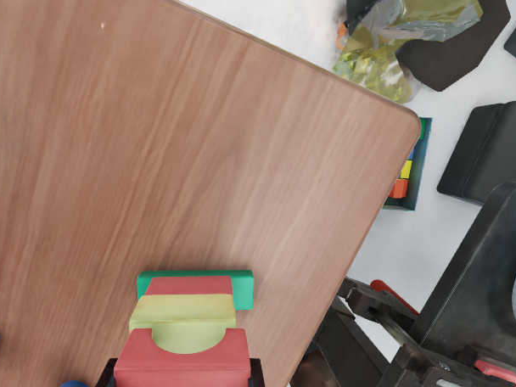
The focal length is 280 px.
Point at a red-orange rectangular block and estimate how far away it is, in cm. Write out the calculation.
Pixel: (218, 283)
Opposite edges: (149, 284), (232, 287)
Span in pixels = √((232 − 149)² + (287 − 284)²) = 83 px
Actual span ≈ 6.0 cm
Depth = focal length × actual span ÷ span in pixels = 280 × 6.0 ÷ 83 = 20.2 cm
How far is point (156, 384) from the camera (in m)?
0.12
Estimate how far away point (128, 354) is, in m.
0.13
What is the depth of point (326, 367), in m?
1.08
